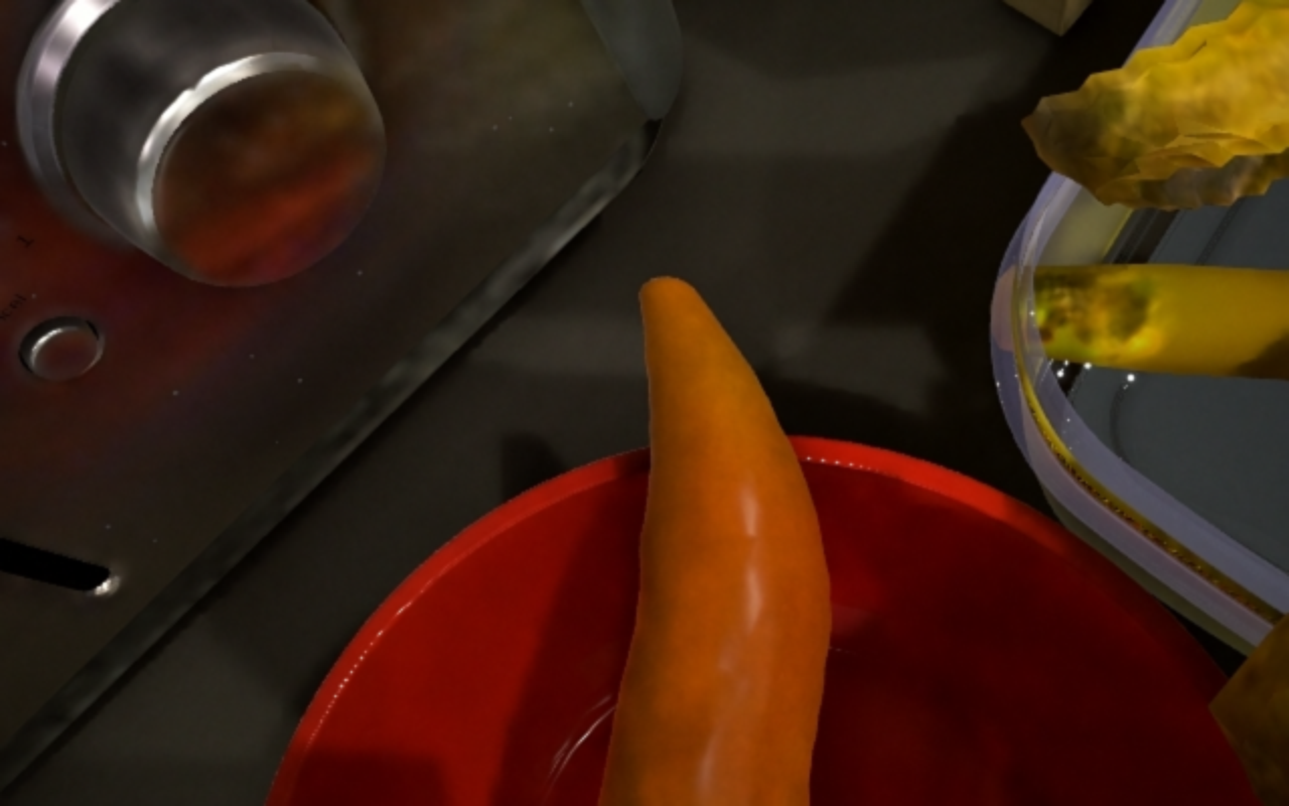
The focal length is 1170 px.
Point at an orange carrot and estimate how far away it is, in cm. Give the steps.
Position in the image: (722, 472)
Edge pixels: (640, 541), (825, 556)
Size in pixels = √((825 − 640)² + (556 − 541)²) = 186 px
Physical size ≈ 2.3 cm
Depth = focal length × physical size / size in pixels = 1170 × 2.3 / 186 = 14.5 cm
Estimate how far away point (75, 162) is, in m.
0.13
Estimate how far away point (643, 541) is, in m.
0.15
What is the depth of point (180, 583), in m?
0.20
